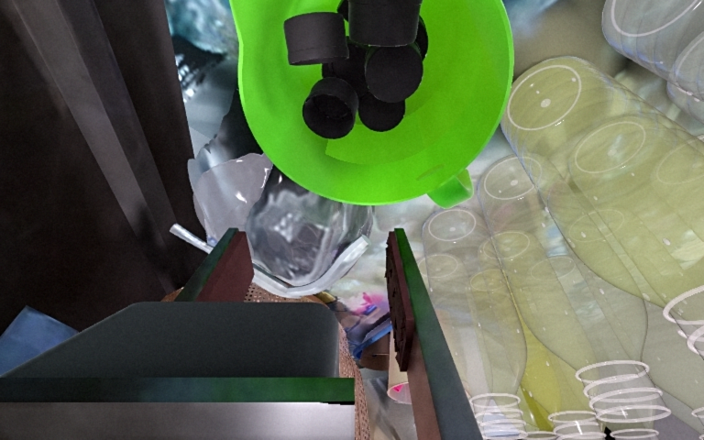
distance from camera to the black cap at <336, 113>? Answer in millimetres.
206 mm.
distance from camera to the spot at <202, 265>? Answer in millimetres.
94 mm.
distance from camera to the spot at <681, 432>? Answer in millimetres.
371 mm.
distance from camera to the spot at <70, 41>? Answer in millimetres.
354 mm.
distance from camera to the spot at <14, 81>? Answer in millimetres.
345 mm.
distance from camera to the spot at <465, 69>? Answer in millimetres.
176 mm.
